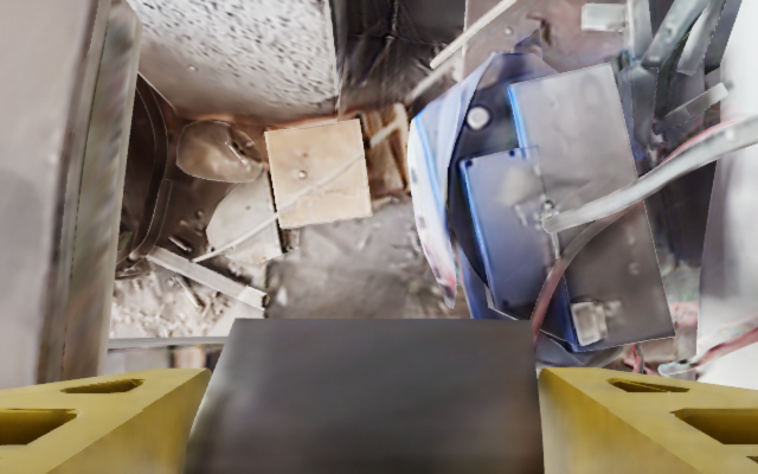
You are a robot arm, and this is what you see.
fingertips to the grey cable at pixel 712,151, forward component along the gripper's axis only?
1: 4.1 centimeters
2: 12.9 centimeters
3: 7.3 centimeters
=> 2: 12.9 centimeters
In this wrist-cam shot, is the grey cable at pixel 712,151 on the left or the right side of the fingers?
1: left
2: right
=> 2: right
